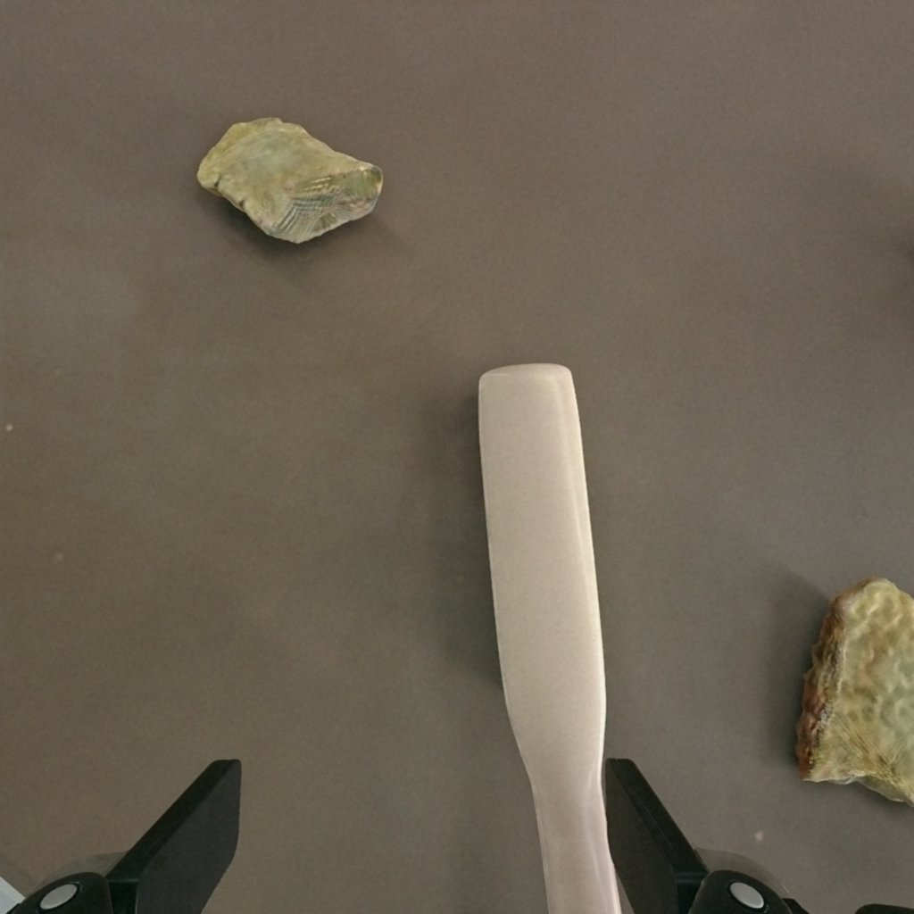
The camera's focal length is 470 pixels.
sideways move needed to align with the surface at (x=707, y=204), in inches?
5.5 inches right.
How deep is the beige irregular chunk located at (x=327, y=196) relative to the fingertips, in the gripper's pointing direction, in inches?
2.8 inches.
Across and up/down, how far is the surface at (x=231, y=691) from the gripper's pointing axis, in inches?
3.7 inches left, then 0.6 inches down.
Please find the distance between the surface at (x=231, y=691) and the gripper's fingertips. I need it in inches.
5.2 inches.
